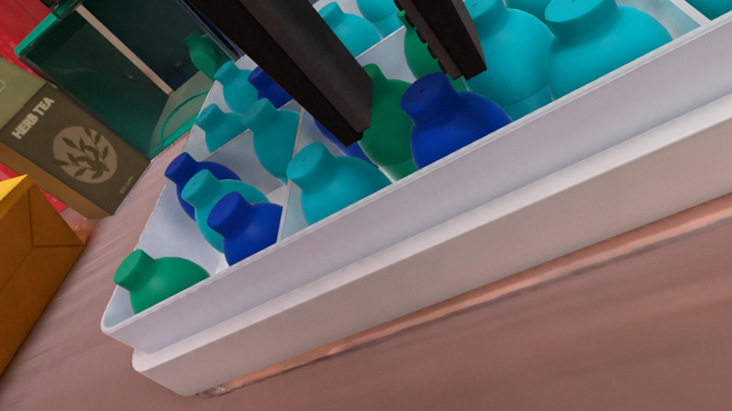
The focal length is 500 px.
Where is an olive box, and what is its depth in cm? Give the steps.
Pixel: (38, 127)
Endpoints: (13, 171), (66, 97)
Size in the image = √((66 - 13)² + (171 - 97)²) = 91 px
Physical size ≈ 6.7 cm
Depth = focal length · physical size / size in the image = 500 · 6.7 / 91 = 36.8 cm
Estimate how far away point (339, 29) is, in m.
0.204
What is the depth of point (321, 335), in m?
0.139
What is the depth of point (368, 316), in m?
0.132
